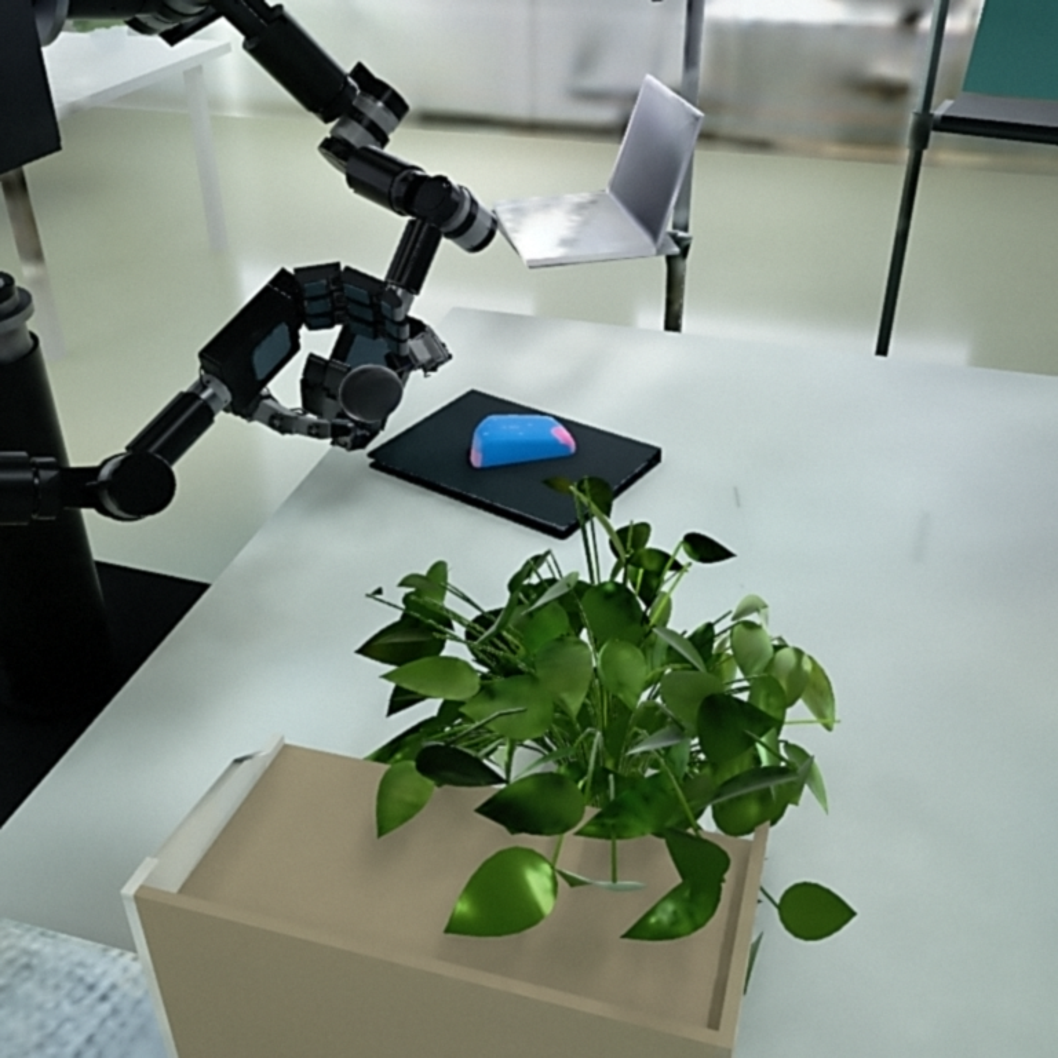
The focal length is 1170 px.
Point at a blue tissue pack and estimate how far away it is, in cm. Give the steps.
Location: (537, 430)
Endpoints: (472, 443), (565, 430)
Span in pixels = √((565 − 472)² + (443 − 430)²) = 94 px
True span ≈ 13.0 cm
Distance from the camera = focal length × true span ÷ span in pixels = 1170 × 13.0 ÷ 94 = 161.8 cm
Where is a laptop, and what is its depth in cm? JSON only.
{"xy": [566, 229], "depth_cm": 208.1}
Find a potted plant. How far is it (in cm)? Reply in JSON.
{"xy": [650, 792], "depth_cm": 66.5}
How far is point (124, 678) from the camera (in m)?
1.746
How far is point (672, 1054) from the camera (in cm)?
60.1
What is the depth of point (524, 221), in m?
2.134
